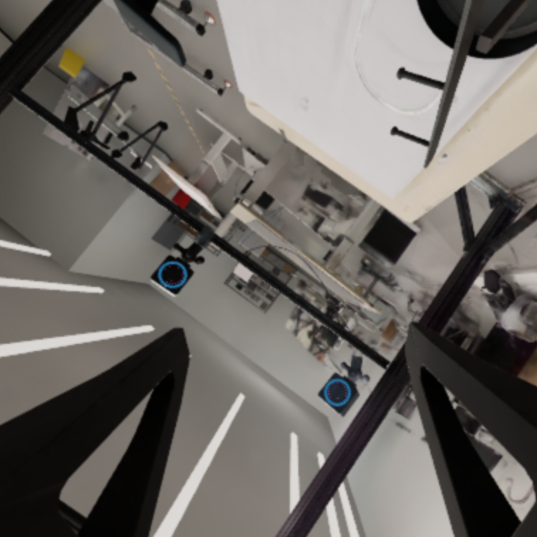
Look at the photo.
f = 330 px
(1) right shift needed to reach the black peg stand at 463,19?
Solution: yes
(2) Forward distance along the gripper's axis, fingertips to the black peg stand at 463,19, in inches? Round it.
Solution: 6 inches
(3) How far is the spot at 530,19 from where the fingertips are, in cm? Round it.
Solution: 43 centimetres
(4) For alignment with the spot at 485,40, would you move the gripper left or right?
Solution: right
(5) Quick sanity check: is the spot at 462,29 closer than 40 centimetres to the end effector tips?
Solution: yes
